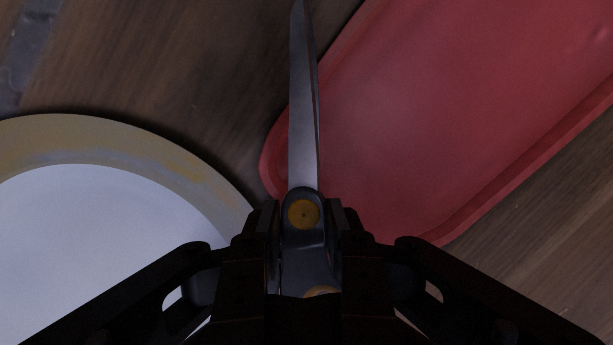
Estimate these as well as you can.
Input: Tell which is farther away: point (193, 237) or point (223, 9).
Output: point (193, 237)
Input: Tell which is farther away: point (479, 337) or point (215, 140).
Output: point (215, 140)
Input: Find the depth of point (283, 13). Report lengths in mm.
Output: 179 mm
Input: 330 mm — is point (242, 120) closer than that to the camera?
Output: yes
